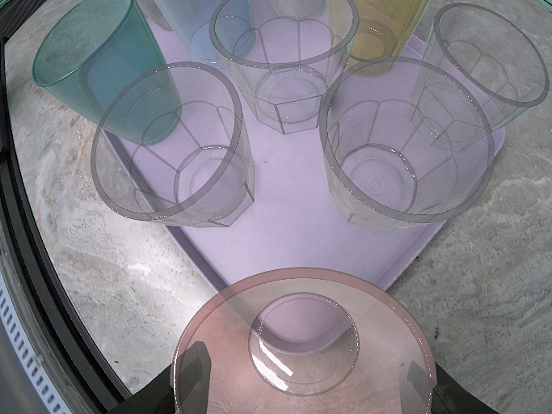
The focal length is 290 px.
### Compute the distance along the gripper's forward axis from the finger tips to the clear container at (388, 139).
About 132 millimeters.

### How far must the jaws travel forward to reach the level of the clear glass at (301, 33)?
About 158 millimeters.

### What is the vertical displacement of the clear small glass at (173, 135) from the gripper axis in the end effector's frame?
Up by 59 millimeters.

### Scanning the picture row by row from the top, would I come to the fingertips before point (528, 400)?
Yes.

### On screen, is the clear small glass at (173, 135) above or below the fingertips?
Above.

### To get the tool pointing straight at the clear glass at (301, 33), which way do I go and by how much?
Left by 4 millimeters; up by 125 millimeters.

